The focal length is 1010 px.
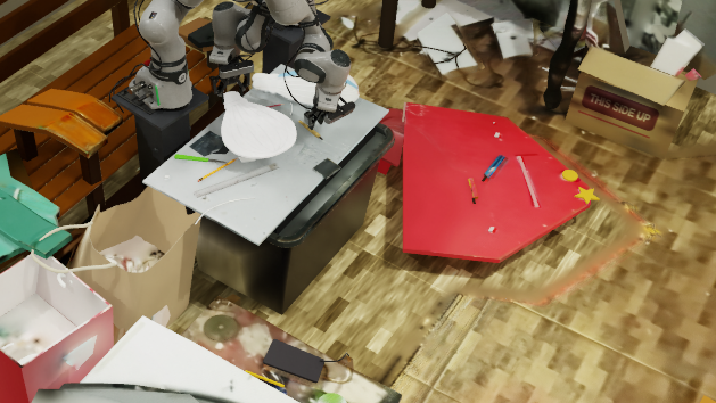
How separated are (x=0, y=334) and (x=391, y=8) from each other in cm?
232.7

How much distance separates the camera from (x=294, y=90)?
145.17 inches

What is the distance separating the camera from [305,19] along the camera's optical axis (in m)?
3.23

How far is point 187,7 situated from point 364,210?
3.600 feet

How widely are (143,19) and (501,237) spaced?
4.991 feet

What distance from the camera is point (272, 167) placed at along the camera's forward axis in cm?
340.7

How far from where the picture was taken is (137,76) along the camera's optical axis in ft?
11.16

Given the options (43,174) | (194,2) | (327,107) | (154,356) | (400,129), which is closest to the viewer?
(154,356)

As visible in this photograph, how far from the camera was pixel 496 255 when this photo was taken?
3677mm

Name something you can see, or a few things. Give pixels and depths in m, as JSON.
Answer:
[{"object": "thick white slab", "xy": [156, 352], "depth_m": 2.792}, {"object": "red sheet", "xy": [431, 130], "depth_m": 4.158}, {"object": "cardboard box", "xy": [627, 107], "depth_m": 4.318}]

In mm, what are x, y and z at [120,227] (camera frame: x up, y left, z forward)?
(-92, 854, 3608)

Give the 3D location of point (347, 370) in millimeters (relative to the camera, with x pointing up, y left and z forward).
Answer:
(-479, 29, 2850)

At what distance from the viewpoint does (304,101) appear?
3.65 m

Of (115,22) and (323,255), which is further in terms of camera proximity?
(115,22)

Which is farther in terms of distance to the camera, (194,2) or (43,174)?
(43,174)

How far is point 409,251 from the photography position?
367.1 centimetres

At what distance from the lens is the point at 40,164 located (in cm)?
356.6

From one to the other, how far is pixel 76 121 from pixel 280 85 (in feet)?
2.45
